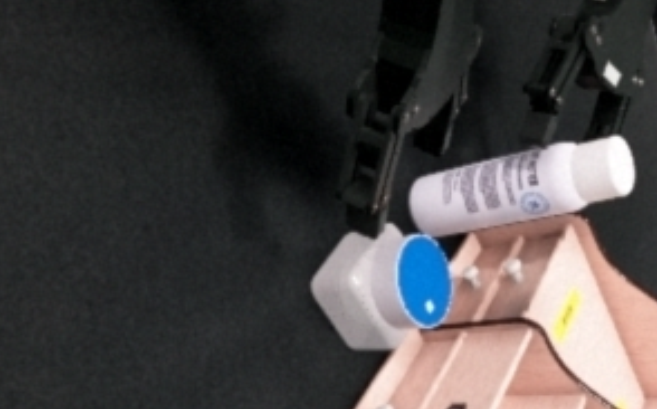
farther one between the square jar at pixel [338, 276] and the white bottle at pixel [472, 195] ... the white bottle
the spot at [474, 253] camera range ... 55.3 cm
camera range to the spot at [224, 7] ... 42.7 cm
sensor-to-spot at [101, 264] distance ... 34.2 cm
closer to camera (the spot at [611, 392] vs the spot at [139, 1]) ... the spot at [139, 1]
